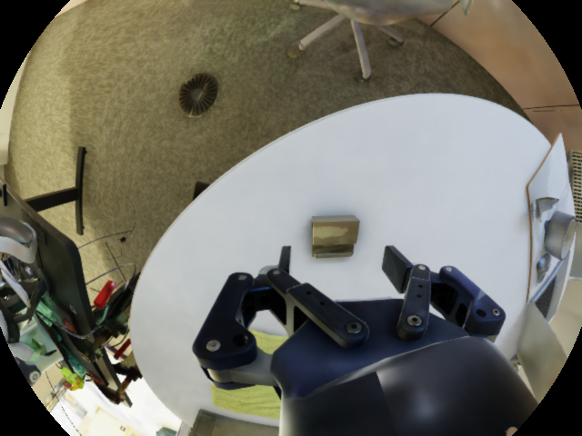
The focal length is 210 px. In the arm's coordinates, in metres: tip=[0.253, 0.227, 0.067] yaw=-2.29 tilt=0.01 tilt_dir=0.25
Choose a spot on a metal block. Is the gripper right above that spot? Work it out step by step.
Metal block: at (343, 238)
Spot straight below the gripper: (331, 238)
Gap right in the image ≈ 0.011 m
Gap up in the image ≈ 0.000 m
Image right, in the arm's axes = (cos(yaw), sin(yaw)) = (cos(-2.29), sin(-2.29)) = (-0.659, -0.752)
Image up, in the arm's axes = (-sin(yaw), cos(yaw)) = (0.752, -0.659)
Move = gap right × image right + gap up × image up = 0.011 × (-0.659, -0.752) + 0.000 × (0.752, -0.659) = (-0.007, -0.008) m
Goal = tip + move = (0.253, 0.227) + (-0.007, -0.008) = (0.246, 0.219) m
Distance to move = √((-0.007)² + (-0.008)²) = 0.011 m
Lined up (within 0.02 m)? 0.011 < 0.02, so yes
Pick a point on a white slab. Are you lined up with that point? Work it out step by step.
White slab: at (532, 199)
Spot straight below the gripper: (331, 238)
Gap right in the image ≈ 0.343 m
Gap up in the image ≈ 0.053 m
Image right, in the arm's axes = (cos(yaw), sin(yaw)) = (cos(-2.29), sin(-2.29)) = (-0.659, -0.752)
Image up, in the arm's axes = (-sin(yaw), cos(yaw)) = (0.752, -0.659)
Move = gap right × image right + gap up × image up = 0.343 × (-0.659, -0.752) + 0.053 × (0.752, -0.659) = (-0.186, -0.293) m
Goal = tip + move = (0.253, 0.227) + (-0.186, -0.293) = (0.067, -0.066) m
Distance to move = √((-0.186)² + (-0.293)²) = 0.347 m
Lined up (within 0.02 m)? 0.347 ≥ 0.02, so no
